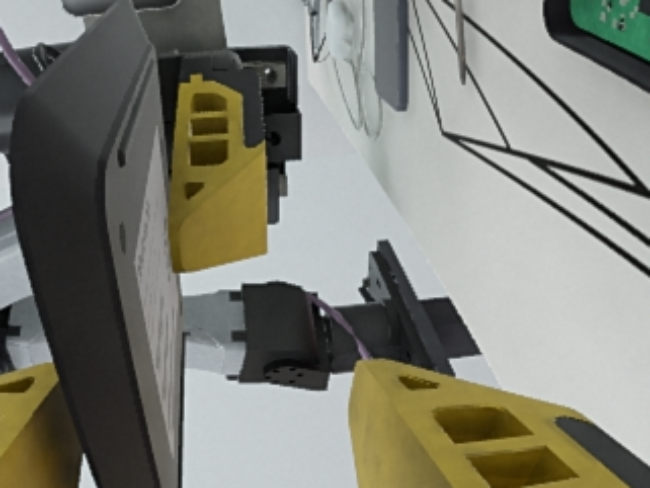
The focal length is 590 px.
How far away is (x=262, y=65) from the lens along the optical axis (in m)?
0.209

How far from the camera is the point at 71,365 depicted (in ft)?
0.212

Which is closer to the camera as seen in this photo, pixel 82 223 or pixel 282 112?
pixel 82 223

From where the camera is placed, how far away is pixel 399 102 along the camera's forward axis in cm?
45.4

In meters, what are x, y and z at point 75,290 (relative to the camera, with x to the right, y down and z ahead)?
(-0.029, 0.005, 0.064)

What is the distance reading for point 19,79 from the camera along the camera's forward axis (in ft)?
0.827

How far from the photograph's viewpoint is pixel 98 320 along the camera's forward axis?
0.069m

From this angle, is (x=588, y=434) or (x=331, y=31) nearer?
(x=588, y=434)

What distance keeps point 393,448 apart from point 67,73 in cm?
6.6

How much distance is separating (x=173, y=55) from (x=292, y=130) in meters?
0.052

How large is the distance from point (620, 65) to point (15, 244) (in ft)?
1.118

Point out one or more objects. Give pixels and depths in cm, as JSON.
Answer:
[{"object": "black case cover", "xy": [114, 181], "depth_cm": 7.4}]

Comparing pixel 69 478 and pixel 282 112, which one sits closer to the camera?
pixel 69 478

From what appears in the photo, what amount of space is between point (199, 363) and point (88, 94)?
43.0cm

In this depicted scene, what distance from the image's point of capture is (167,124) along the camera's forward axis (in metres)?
0.206

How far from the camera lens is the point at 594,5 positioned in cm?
18.8

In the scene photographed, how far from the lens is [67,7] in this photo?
0.551 ft

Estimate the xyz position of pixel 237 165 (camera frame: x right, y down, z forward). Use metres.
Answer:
(-0.023, -0.021, 0.154)
